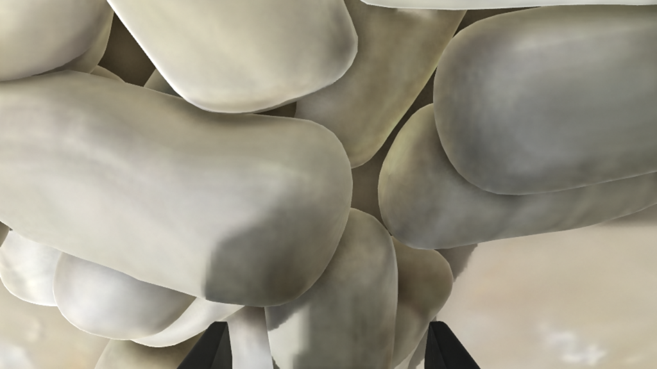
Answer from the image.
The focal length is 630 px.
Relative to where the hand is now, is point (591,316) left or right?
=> Right
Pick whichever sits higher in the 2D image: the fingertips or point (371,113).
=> Point (371,113)
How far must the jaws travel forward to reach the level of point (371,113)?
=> 0.9 cm
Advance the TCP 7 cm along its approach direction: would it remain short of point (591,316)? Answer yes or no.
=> No
